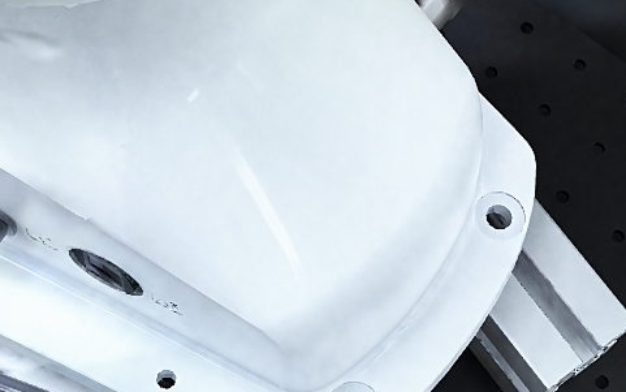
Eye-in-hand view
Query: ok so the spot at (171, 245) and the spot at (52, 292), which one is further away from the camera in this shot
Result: the spot at (52, 292)
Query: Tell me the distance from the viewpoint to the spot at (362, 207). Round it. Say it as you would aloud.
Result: thirty-nine centimetres
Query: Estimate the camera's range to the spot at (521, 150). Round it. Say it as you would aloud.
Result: forty-seven centimetres
